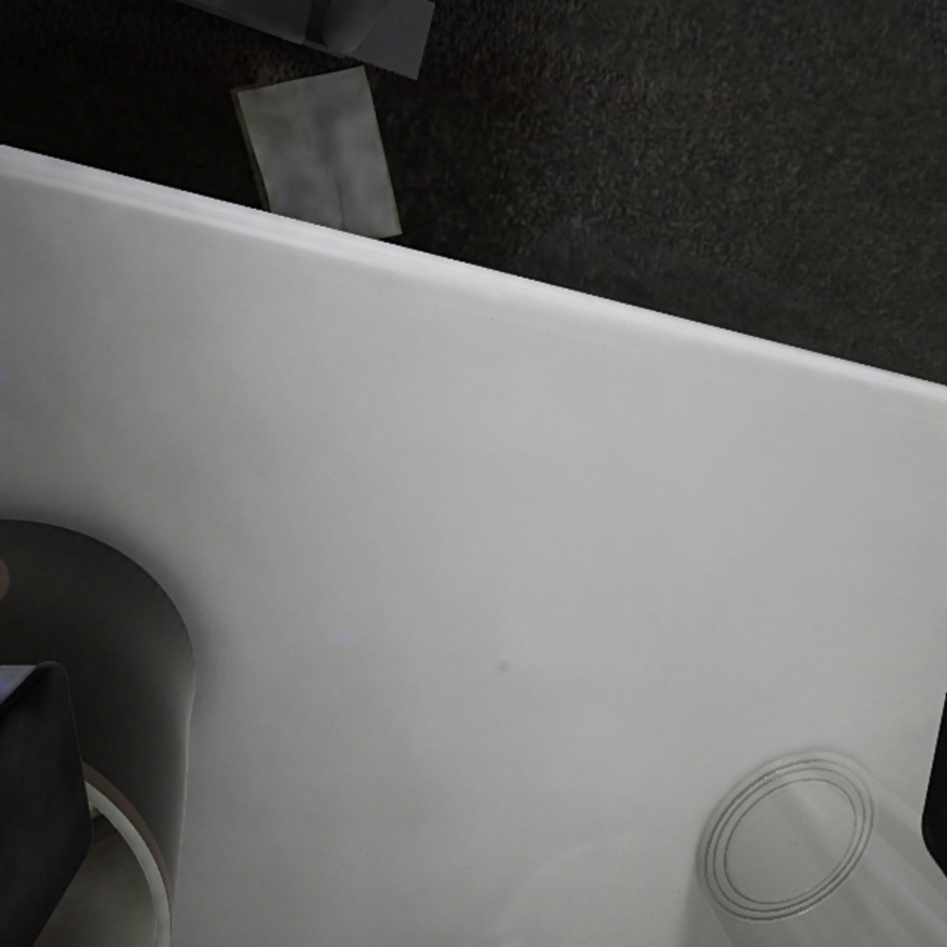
Query: fingertips—the point at [526, 284] distance?
A: 7.3 cm
B: 14.9 cm
Result: B
Query: Is the point at [383, 897] positioned less than 10 cm from the arm's fingertips?
A: Yes
B: No
Result: B
Query: How much approach distance remains between the fingertips and the point at [320, 413]?
A: 12.8 cm
B: 6.4 cm
Result: A
Query: Estimate how far the point at [320, 413] sits to the left or right of the gripper tips.
A: 4.2 cm right
B: 4.2 cm left
Result: B
